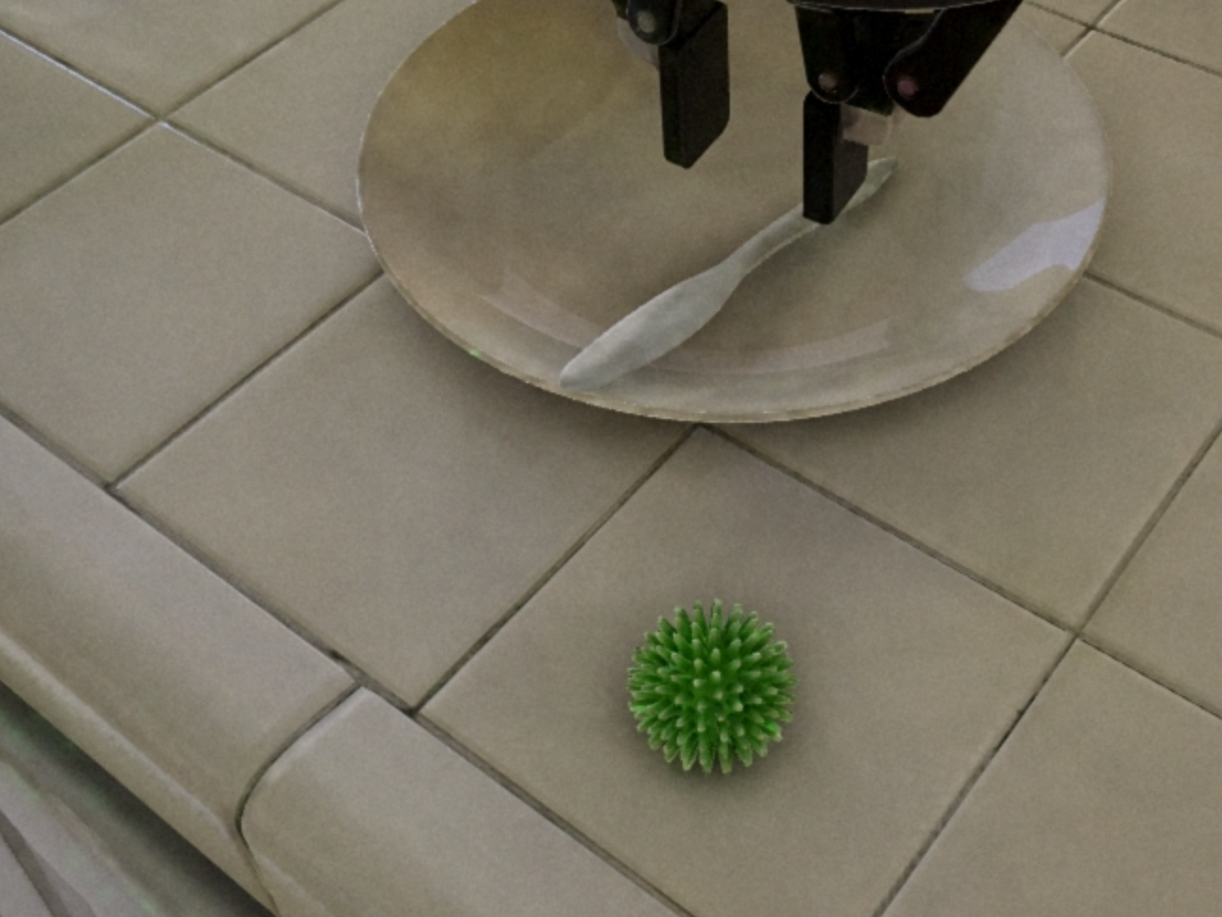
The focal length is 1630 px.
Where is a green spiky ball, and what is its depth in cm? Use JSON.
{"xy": [717, 702], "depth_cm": 34.7}
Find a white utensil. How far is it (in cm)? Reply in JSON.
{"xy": [698, 291], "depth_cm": 43.5}
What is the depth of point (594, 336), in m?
0.447
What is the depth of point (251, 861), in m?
0.383
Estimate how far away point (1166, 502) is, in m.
0.415
